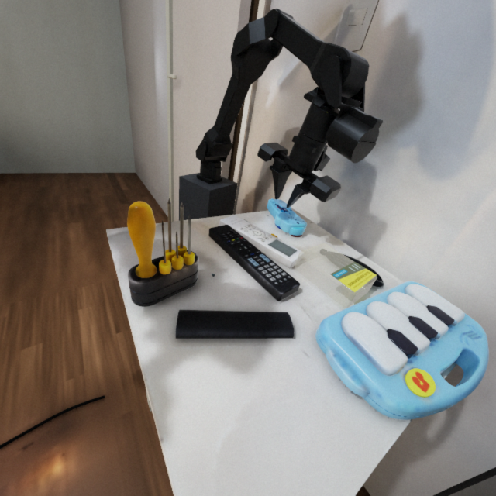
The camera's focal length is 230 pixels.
Q1. How much length does the clear plastic case located at (323, 268) have?
A1. 12.8cm

Q2. What gripper opening do I need for the black elongated bar located at (243, 326)?
A2. 3.6cm

Q3. Of the black elongated bar located at (243, 326) and the large yellow screwdriver located at (141, 240), which is a longer way from the camera?
A3. the black elongated bar

Q4. Kindly provide the distance between the black elongated bar located at (243, 326) and the small yellow screwdriver located at (170, 254).
A4. 13.8cm

